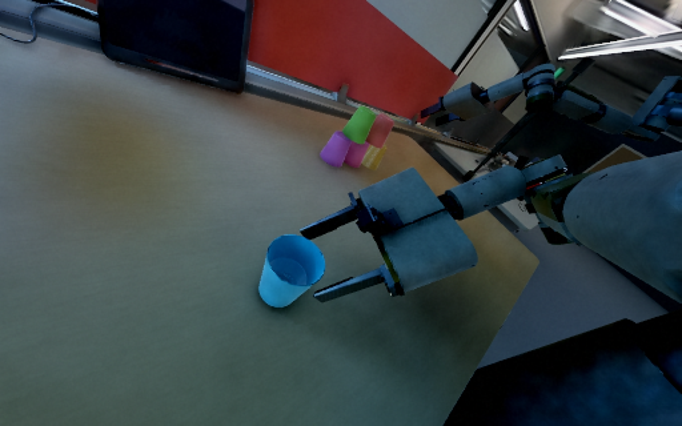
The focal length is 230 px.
What's the front-to-back distance from the spot at (x=165, y=161) to the purple plastic cup at (x=337, y=151), relative to the camera (cm)?
About 25.3 cm.
How far away does the blue plastic cup at (x=295, y=254) sit from the point where this was shot (cm)?
Estimated at 32.7 cm.
Depth of the green plastic cup at (x=358, y=120) from the viewer (cm)?
Maybe 62.4 cm.
Let me know how far beyond the spot at (x=140, y=406) the spot at (x=249, y=304) sits along the viewing direction. (Unit: cm)
The gap is 10.1 cm.
Is the spot at (x=157, y=413) set back farther from the camera than the spot at (x=129, y=80)? True or false?
False.
Tell me how far into the scene the spot at (x=101, y=11) sits, measured from the camera. (Unit: cm)
Depth: 47.0 cm.
How far from the camera would you say the spot at (x=187, y=23) is (cm)?
That's 55.3 cm.
